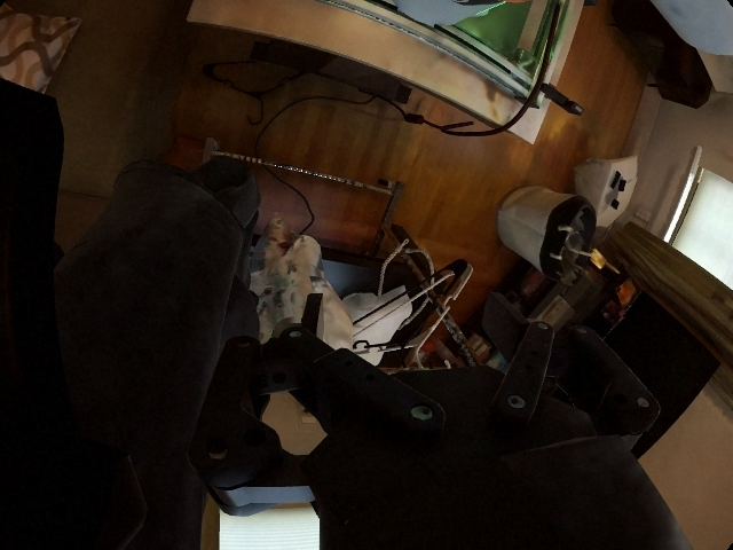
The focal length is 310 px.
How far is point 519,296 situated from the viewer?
1.683 meters

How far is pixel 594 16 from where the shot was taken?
0.930 metres

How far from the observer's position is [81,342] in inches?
2.91

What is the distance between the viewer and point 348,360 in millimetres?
89

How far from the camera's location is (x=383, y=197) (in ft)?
4.183

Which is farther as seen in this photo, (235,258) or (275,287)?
(275,287)

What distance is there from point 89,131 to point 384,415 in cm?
85.8

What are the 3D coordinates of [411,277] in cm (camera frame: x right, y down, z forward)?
(13.9, 0.9, 95.4)

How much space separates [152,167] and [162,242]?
12.8 cm

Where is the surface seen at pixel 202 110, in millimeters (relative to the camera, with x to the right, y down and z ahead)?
(-587, -587, 902)

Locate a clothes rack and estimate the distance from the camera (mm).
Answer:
(383, 227), 1195 mm

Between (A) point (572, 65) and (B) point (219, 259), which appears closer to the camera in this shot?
(B) point (219, 259)

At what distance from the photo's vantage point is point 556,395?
135.2 centimetres

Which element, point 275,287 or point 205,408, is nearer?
point 205,408

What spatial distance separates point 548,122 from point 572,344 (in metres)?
1.600

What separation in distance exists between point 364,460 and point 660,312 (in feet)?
5.868

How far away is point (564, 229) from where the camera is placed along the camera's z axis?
1060 mm

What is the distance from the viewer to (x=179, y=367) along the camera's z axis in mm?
114

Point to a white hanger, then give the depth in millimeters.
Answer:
[415,344], 645 millimeters
